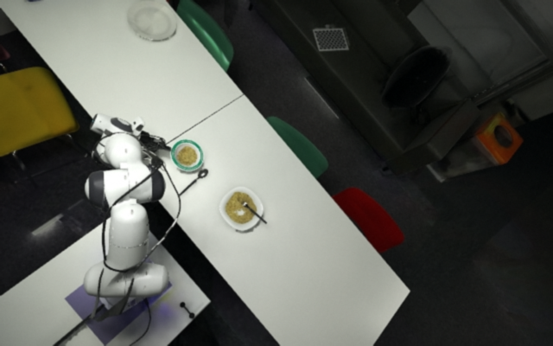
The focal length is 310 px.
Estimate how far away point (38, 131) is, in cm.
165.9
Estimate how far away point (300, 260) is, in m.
1.64
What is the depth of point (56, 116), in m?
1.72
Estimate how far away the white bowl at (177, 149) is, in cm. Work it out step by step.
True size: about 16.4 cm
Opposite edges: (170, 155), (203, 155)
Size in the image = 203 - 170 = 33 px
Depth = focal length * true size / size in the image = 310 * 16.4 / 33 = 154.1 cm
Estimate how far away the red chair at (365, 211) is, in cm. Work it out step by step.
True size: about 47.4 cm
Opposite edges: (346, 189), (394, 246)
Size in the image = sqrt((394 - 346)^2 + (246 - 189)^2) = 75 px
Depth = focal length * true size / size in the image = 310 * 47.4 / 75 = 195.9 cm
